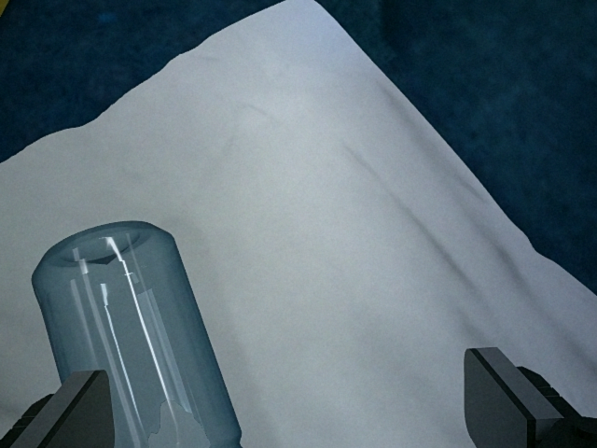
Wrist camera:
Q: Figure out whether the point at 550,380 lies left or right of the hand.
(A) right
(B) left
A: (A) right
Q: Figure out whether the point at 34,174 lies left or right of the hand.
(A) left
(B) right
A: (A) left
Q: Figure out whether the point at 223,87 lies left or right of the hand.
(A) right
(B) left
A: (B) left
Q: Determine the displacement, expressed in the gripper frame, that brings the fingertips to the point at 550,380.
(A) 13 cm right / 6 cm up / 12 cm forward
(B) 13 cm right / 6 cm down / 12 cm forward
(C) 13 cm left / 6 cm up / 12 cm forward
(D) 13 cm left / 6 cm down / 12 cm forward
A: (B) 13 cm right / 6 cm down / 12 cm forward
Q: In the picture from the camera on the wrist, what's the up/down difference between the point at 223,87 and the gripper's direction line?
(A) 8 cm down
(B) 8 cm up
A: (B) 8 cm up
